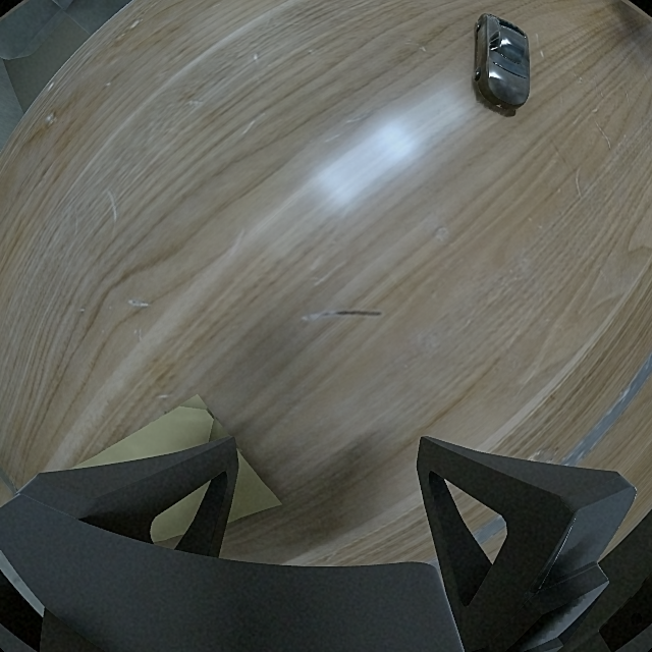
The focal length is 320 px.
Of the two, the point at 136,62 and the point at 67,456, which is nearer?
the point at 136,62

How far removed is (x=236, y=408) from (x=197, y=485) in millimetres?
88

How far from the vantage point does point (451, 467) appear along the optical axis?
0.078 metres

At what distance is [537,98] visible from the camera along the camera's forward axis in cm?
12.6

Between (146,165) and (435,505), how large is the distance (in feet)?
0.658

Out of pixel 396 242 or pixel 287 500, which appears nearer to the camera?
pixel 396 242

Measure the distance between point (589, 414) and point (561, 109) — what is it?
0.208 m

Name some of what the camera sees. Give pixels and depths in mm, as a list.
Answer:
- dark grey toy car [509, 64]: 109 mm

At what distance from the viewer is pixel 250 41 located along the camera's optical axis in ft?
0.397

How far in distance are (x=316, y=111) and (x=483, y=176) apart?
0.091 metres

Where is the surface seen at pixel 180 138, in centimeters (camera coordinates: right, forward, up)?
(-7.6, 13.2, 9.8)

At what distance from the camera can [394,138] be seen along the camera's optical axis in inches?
5.28

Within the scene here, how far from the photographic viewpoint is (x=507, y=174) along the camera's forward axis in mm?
137

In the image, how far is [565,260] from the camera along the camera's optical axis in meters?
0.145

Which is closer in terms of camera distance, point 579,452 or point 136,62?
point 136,62

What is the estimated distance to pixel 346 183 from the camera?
0.455ft

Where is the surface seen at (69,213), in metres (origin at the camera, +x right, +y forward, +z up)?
(-0.154, 0.138, 0.068)

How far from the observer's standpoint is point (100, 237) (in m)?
0.141
